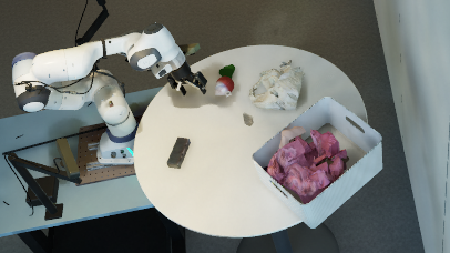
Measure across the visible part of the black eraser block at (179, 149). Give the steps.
Real span ≈ 12.9 cm
Endpoints: (172, 167), (185, 137)
Span in pixels = √((185 − 172)² + (167 − 137)²) = 33 px
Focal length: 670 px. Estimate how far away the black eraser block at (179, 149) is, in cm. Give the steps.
Distance from the camera = focal length × real span ÷ span in pixels = 670 × 12.9 ÷ 33 = 261.9 cm
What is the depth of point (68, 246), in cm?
342.9
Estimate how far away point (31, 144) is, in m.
2.993
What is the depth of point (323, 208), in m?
2.257
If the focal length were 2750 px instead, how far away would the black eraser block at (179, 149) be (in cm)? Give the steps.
Distance from the camera = focal length × real span ÷ span in pixels = 2750 × 12.9 ÷ 33 = 1075.0 cm
